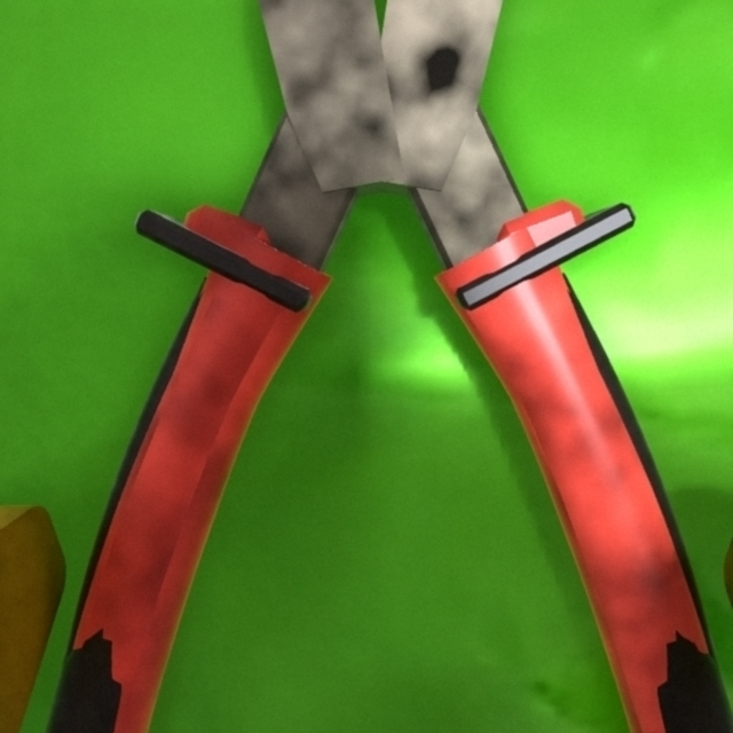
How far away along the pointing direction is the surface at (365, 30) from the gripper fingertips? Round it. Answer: 2 cm
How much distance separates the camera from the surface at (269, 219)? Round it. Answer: 9 cm
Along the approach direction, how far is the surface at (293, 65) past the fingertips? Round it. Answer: 2 cm
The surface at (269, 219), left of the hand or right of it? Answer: left
